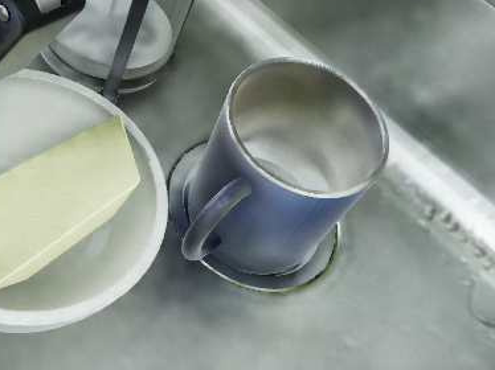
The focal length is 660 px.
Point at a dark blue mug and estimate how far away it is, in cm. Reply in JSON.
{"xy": [282, 131], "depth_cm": 41.4}
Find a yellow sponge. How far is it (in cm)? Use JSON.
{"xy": [41, 210], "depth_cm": 25.1}
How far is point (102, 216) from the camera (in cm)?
25.9
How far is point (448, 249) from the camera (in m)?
0.435
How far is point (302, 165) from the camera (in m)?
0.425
